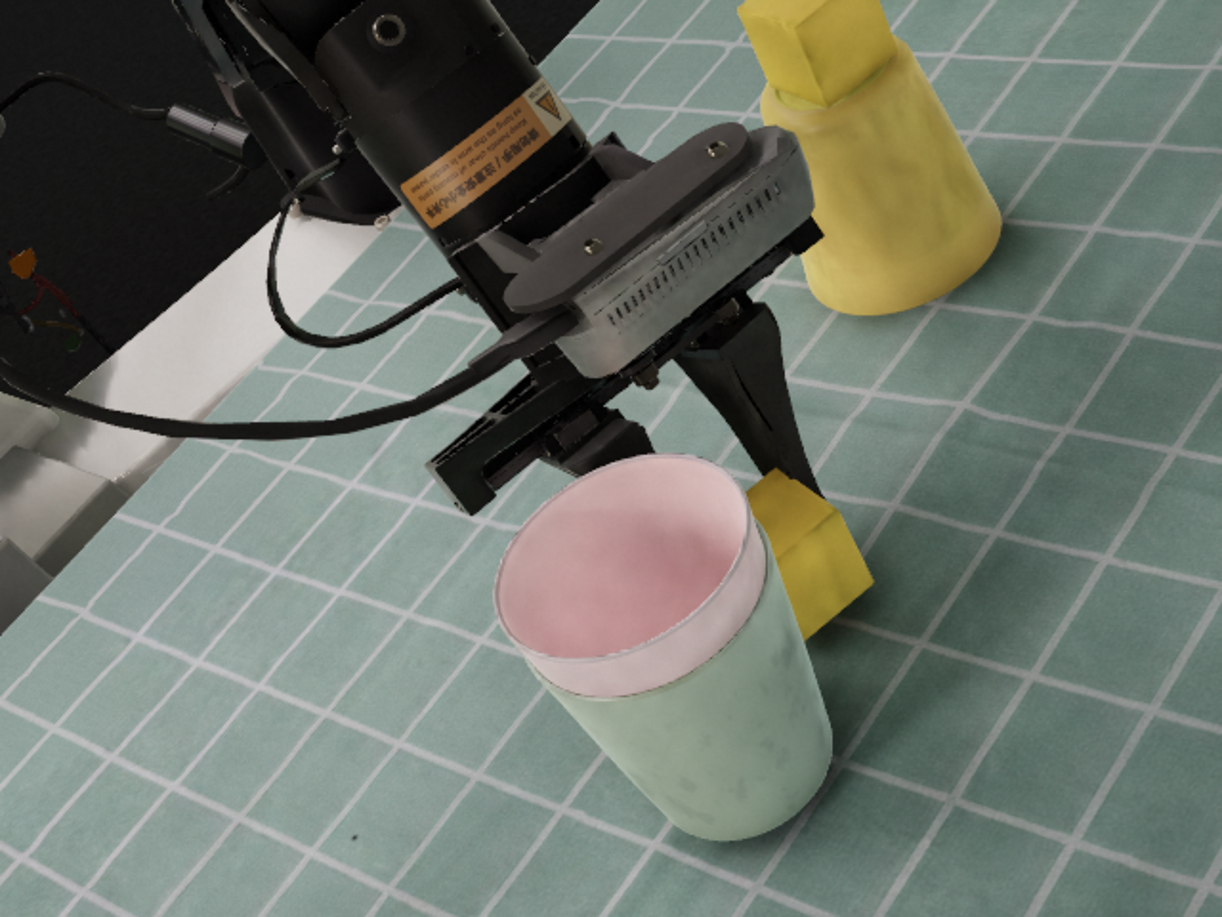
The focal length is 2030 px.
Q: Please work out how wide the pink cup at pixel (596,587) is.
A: 7.5 cm.
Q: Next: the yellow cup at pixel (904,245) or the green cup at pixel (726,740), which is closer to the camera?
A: The green cup.
